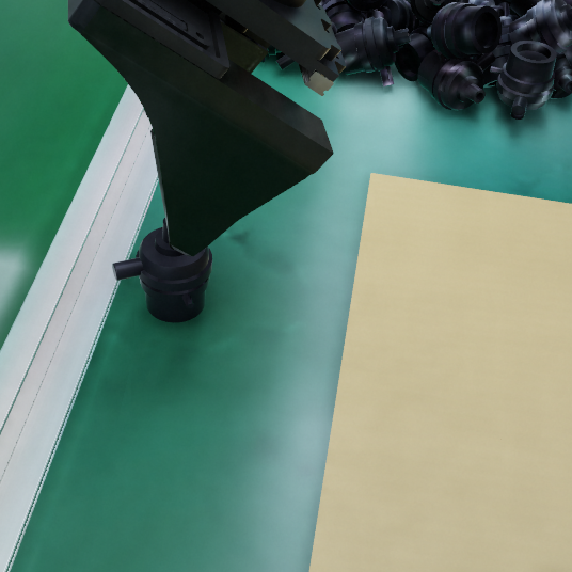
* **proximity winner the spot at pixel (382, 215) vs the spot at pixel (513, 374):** the spot at pixel (513, 374)
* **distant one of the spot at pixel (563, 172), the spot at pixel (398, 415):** the spot at pixel (563, 172)
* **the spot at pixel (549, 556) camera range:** 14.5 inches
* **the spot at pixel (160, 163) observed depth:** 13.6 inches
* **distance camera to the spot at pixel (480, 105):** 24.1 inches
